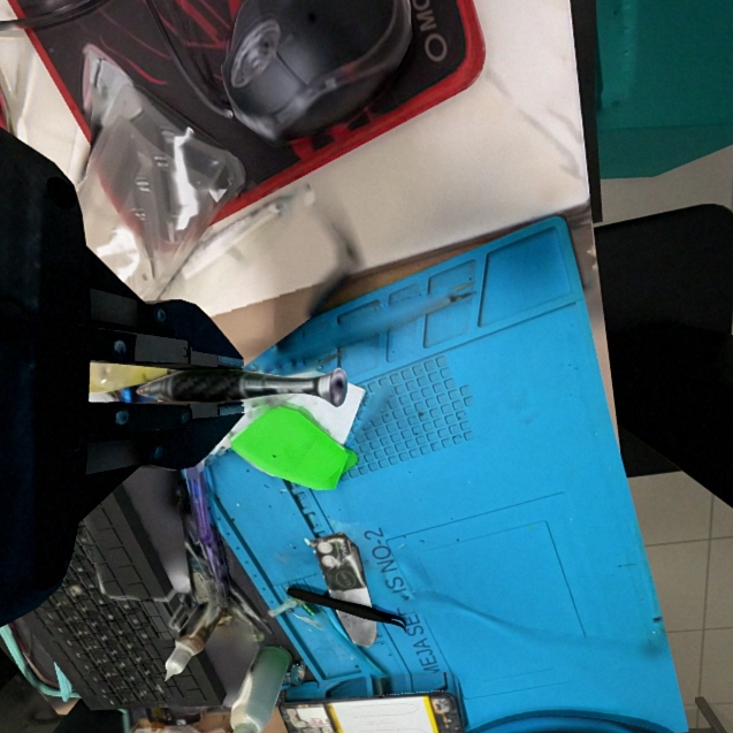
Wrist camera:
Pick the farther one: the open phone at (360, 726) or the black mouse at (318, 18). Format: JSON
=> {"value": "open phone"}
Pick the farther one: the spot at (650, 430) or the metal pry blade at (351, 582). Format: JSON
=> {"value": "spot at (650, 430)"}
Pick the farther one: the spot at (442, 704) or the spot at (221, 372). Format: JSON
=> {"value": "spot at (442, 704)"}
